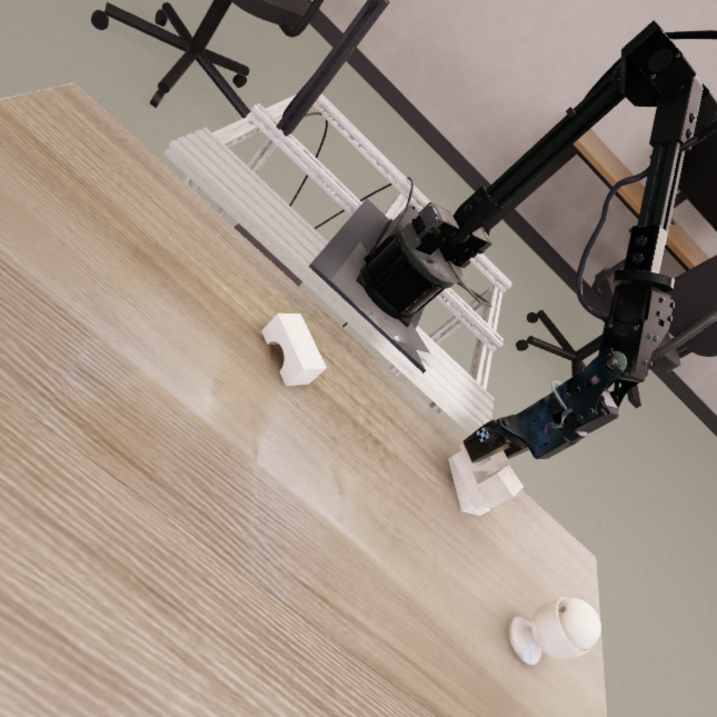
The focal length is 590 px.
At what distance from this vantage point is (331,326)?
651 mm

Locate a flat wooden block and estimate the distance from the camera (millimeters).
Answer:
[476,477], 613 millimeters

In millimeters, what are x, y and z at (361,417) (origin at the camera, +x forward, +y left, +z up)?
(596, -3, -59)

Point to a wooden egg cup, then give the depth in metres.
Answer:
(547, 635), 0.525 metres

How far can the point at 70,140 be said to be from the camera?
54.4cm

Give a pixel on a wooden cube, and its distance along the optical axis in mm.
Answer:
(504, 478), 593 mm

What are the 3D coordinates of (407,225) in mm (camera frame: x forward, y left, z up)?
(673, -55, 151)

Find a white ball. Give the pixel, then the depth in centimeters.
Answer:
(581, 625), 51.3 centimeters

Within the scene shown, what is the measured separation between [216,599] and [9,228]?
0.347 metres

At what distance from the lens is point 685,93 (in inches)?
20.08

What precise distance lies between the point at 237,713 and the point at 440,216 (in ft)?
1.734

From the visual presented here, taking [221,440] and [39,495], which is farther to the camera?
[221,440]

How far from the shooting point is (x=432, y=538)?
56.4 centimetres

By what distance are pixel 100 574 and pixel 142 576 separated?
0.017 meters

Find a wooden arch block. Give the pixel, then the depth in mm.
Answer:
(300, 356), 538 mm

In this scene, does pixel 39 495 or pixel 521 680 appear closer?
pixel 39 495

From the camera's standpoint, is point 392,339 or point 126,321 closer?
point 126,321

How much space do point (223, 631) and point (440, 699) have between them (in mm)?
293

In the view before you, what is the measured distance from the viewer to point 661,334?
0.528 metres

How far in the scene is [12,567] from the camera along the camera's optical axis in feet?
0.685

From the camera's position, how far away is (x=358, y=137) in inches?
39.70

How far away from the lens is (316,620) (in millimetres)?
432
